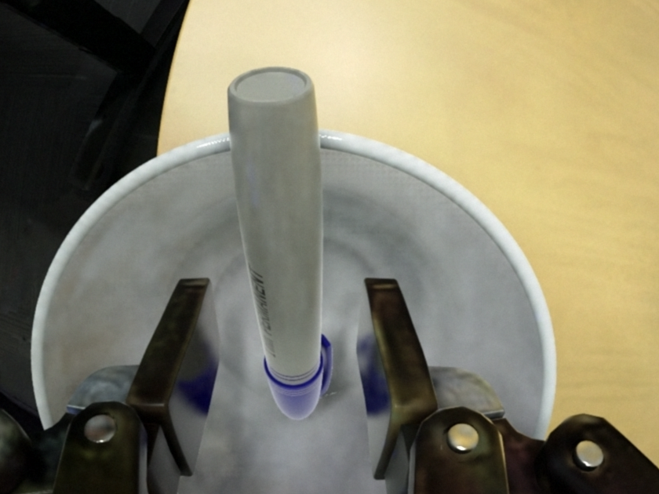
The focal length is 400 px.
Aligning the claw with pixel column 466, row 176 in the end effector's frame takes 7.0 cm right and 1.1 cm up.
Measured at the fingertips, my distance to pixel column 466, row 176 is 10.3 cm.
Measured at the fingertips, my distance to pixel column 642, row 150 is 19.4 cm.
